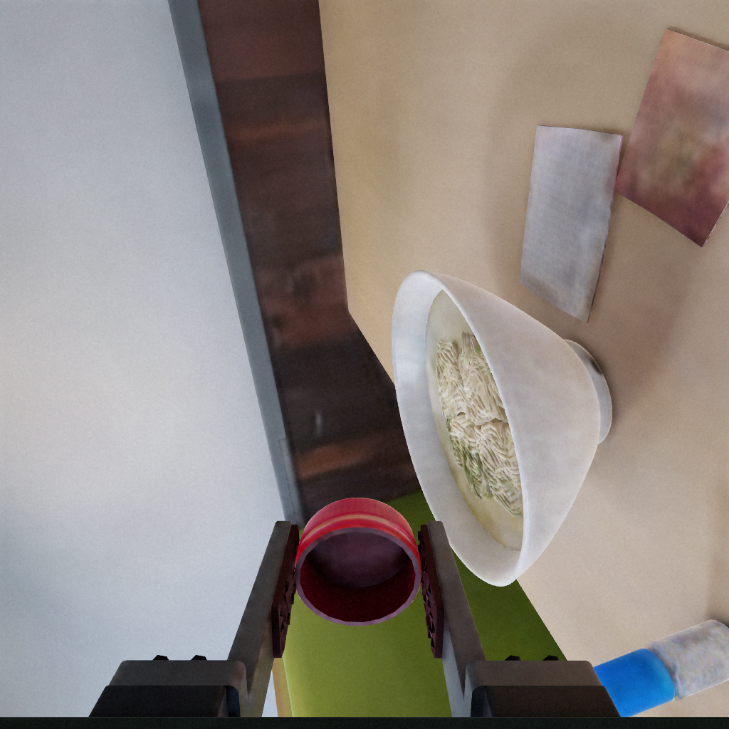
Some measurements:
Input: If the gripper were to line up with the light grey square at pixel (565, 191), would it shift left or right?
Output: right
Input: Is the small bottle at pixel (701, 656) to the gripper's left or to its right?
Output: right
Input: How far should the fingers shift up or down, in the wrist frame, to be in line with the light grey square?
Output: 127 mm up
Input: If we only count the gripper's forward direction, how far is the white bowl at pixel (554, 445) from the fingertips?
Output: roughly 84 mm
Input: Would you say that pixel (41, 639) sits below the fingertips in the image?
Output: yes
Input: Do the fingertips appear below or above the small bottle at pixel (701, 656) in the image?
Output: above
